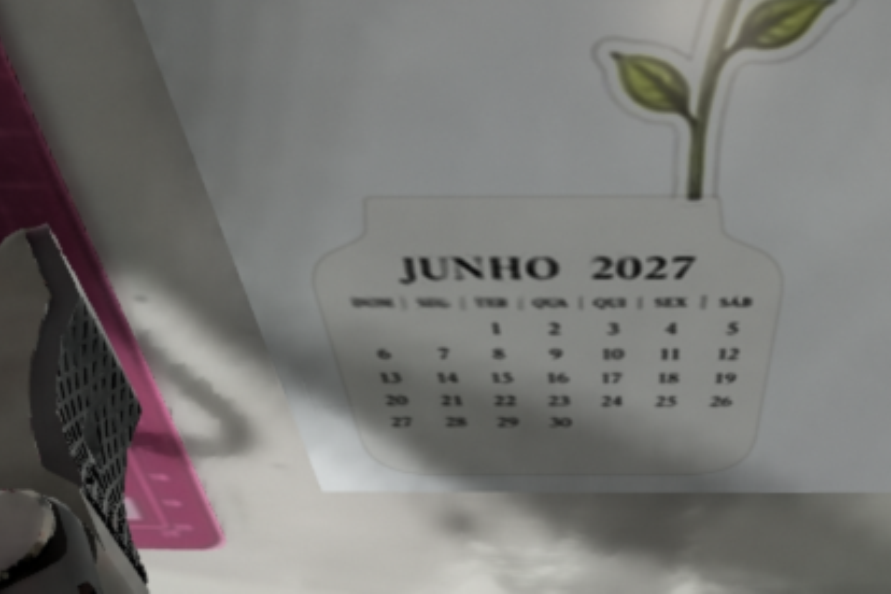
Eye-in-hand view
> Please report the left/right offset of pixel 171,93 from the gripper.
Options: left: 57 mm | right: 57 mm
left: 57 mm
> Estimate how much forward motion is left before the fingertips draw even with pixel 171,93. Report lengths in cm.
0.7 cm.
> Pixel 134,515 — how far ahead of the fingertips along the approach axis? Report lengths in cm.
0.8 cm.
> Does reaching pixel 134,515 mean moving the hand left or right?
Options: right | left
left
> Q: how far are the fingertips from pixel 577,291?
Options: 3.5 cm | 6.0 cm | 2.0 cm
3.5 cm
